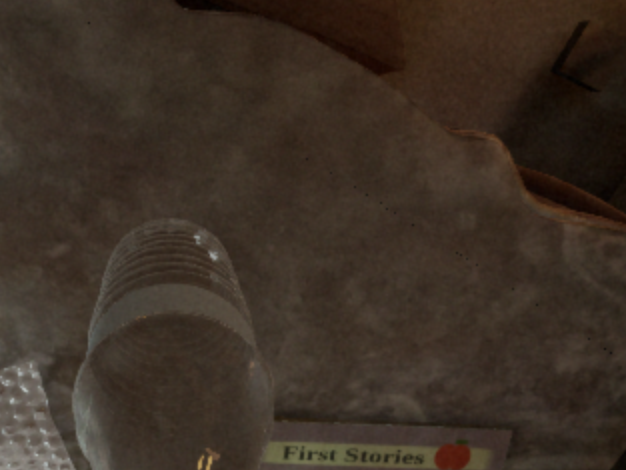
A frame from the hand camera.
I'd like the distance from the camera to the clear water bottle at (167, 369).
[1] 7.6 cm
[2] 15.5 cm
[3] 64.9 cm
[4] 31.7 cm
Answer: [2] 15.5 cm
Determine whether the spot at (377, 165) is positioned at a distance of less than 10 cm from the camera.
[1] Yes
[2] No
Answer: [2] No
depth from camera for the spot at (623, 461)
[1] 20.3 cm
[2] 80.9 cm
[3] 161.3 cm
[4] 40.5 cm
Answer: [4] 40.5 cm
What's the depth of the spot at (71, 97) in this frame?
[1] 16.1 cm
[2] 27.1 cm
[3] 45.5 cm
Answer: [2] 27.1 cm
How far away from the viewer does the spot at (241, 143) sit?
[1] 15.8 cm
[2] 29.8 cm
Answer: [2] 29.8 cm
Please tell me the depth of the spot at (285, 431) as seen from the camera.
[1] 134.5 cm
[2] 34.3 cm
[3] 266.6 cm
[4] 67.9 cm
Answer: [2] 34.3 cm
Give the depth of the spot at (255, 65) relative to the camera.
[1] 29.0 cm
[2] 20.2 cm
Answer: [1] 29.0 cm
